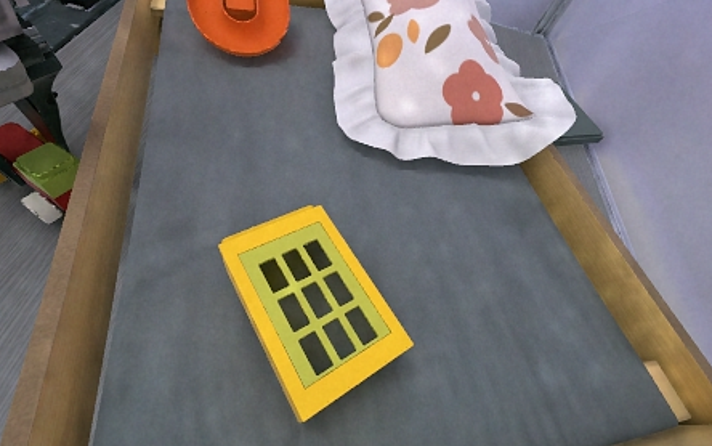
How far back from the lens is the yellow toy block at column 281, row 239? 17.7 cm
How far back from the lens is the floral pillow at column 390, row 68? 29.6 cm
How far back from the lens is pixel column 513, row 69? 34.2 cm
